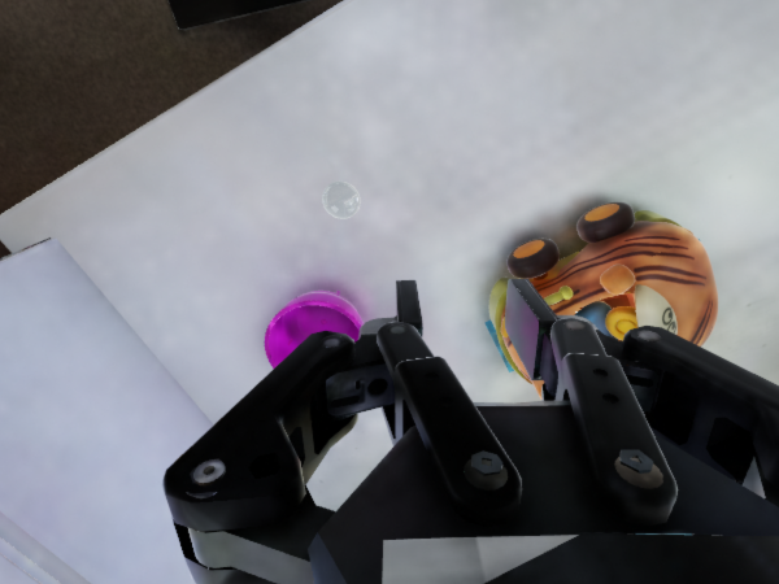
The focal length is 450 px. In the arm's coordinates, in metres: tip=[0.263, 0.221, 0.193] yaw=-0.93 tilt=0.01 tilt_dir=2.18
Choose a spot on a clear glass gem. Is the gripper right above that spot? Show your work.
Clear glass gem: at (342, 199)
Spot straight below the gripper: (434, 230)
Gap right in the image: about -0.053 m
Gap up in the image: about 0.021 m
Image right, in the arm's axes = (cos(yaw), sin(yaw)) = (cos(-0.93), sin(-0.93)) = (0.598, -0.802)
Image up, in the arm's axes = (-sin(yaw), cos(yaw)) = (0.802, 0.598)
Move = gap right * image right + gap up * image up = -0.053 * (0.598, -0.802) + 0.021 * (0.802, 0.598) = (-0.015, 0.055) m
Goal = tip + move = (0.263, 0.221) + (-0.015, 0.055) = (0.248, 0.276) m
Length of the move = sqrt((-0.015)^2 + 0.055^2) = 0.057 m
Lined up (within 0.02 m)? 0.057 >= 0.02, so no
